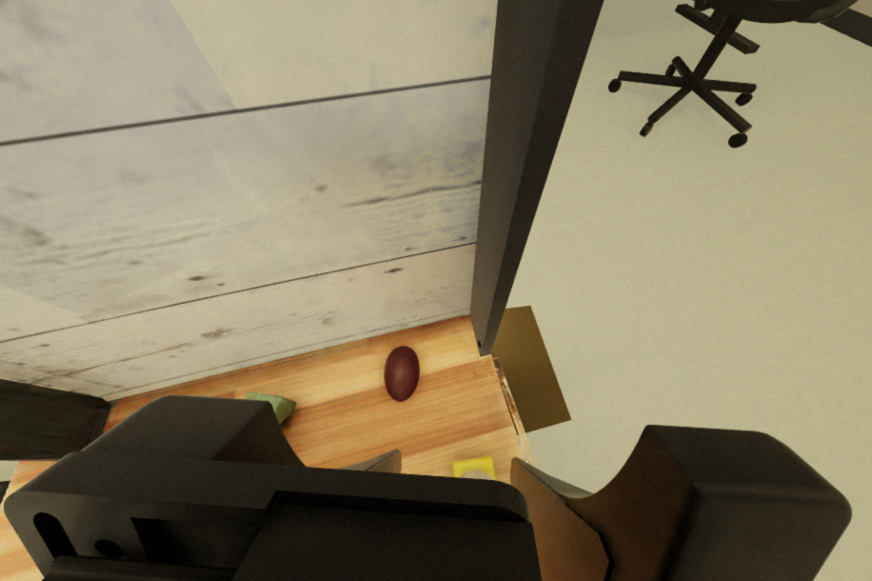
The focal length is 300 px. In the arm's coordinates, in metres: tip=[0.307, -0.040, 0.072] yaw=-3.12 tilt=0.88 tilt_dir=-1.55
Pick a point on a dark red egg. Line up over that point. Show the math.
Dark red egg: at (398, 358)
Spot straight below the gripper: (456, 461)
Gap right in the image ≈ -0.056 m
Gap up in the image ≈ 0.074 m
Image right, in the arm's axes = (cos(yaw), sin(yaw)) = (cos(-3.12), sin(-3.12)) = (-1.000, -0.022)
Image up, in the arm's axes = (-sin(yaw), cos(yaw)) = (0.022, -1.000)
Move = gap right × image right + gap up × image up = -0.056 × (-1.000, -0.022) + 0.074 × (0.022, -1.000) = (0.058, -0.073) m
Target = tip + move = (0.307, -0.040) + (0.058, -0.073) = (0.365, -0.113) m
Distance to move = √(0.058² + (-0.073)²) = 0.093 m
Lined up already (within 0.02 m)? 0.093 ≥ 0.02, so no
